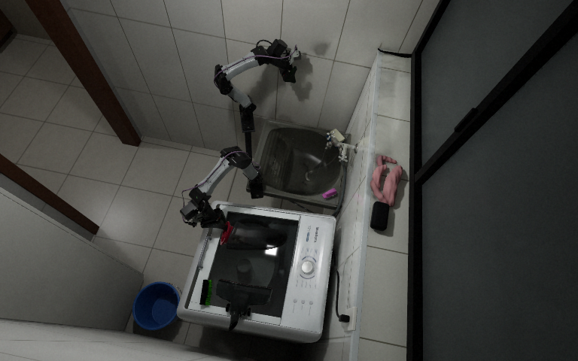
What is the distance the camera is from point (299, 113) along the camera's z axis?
7.398ft

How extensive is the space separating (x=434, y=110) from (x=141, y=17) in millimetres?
1609

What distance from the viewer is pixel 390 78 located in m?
1.59

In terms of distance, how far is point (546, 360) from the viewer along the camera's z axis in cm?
56.7

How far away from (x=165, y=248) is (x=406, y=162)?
6.323ft

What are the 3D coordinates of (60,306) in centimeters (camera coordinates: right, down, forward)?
(-102.4, 56.5, 144.8)

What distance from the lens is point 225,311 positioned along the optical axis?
1.44 meters

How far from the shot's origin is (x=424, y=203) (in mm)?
1211

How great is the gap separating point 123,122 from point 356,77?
1.85 m

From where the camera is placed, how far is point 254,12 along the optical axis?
64.33 inches

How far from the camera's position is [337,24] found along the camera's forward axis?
5.271ft

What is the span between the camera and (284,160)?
2.02 metres

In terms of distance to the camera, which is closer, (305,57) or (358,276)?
(358,276)

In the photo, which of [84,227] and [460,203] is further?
[84,227]

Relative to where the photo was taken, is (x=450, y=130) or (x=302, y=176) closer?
(x=450, y=130)

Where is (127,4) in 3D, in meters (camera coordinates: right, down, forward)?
(-0.867, -0.944, 1.735)

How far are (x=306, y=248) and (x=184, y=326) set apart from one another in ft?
4.22
